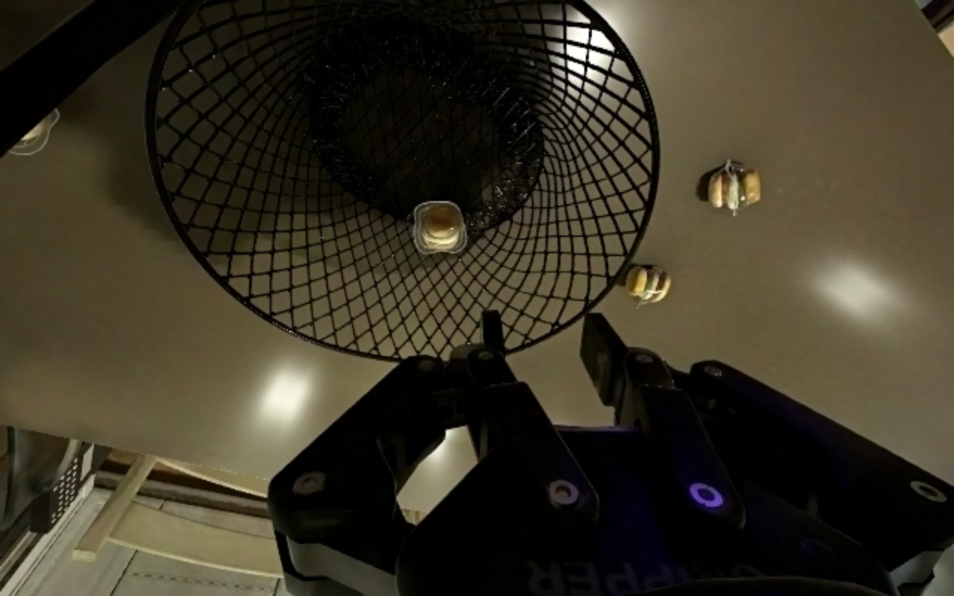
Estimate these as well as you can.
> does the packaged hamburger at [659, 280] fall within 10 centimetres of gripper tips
No.
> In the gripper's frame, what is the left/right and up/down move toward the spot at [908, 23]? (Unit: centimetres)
To center the spot at [908, 23] on the tool axis, the gripper moves 22.9 centimetres right and 14.4 centimetres up.
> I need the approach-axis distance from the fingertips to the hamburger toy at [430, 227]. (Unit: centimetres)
The hamburger toy at [430, 227] is 9.7 centimetres ahead.
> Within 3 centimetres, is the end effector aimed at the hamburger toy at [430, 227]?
No.
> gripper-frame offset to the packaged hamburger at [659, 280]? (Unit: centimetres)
Move the gripper 11.4 centimetres right, 2.0 centimetres down and 12.9 centimetres forward.
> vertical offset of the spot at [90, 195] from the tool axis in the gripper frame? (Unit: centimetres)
In the tool frame, the vertical correction needed to align with the spot at [90, 195] is 4.6 centimetres up.
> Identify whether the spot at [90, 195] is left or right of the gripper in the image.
Left, I think.
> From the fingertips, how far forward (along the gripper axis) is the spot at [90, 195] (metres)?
The spot at [90, 195] is 0.110 metres ahead.
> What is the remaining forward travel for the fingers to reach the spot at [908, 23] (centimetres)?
Around 11.7 centimetres forward.
